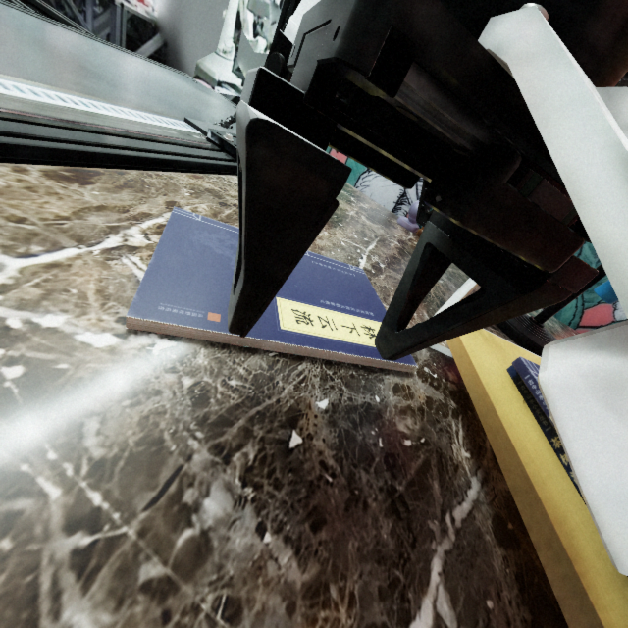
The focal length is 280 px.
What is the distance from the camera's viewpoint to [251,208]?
63mm

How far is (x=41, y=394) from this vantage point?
10.1 centimetres

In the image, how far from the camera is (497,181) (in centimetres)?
6.6

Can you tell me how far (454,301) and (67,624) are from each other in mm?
245

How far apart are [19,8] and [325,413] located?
0.911 meters

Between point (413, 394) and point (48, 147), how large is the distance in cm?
33.4

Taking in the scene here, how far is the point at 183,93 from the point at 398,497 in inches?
30.56

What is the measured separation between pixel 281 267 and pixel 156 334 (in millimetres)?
95

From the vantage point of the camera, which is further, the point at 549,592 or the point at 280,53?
the point at 280,53

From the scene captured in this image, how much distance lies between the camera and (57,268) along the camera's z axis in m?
0.143

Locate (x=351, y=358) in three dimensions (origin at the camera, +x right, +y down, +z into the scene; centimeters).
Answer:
(2.5, 2.9, 18.5)

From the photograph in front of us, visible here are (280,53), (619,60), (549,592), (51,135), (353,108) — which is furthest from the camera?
(280,53)

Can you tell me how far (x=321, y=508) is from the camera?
0.114 metres

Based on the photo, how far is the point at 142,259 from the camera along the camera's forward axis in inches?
6.88

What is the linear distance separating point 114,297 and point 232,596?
0.136 m

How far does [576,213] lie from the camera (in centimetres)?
8.1

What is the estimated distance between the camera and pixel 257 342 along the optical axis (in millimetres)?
159

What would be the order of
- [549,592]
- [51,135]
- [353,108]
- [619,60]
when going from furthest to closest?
[51,135]
[549,592]
[353,108]
[619,60]

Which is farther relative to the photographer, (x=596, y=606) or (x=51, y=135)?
(x=51, y=135)

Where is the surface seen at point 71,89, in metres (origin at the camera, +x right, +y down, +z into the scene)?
(-0.278, -0.257, 0.322)

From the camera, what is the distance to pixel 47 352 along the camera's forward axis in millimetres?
112

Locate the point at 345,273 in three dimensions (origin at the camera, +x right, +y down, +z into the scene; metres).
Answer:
(0.031, -0.039, 0.272)

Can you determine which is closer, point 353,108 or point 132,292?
point 353,108
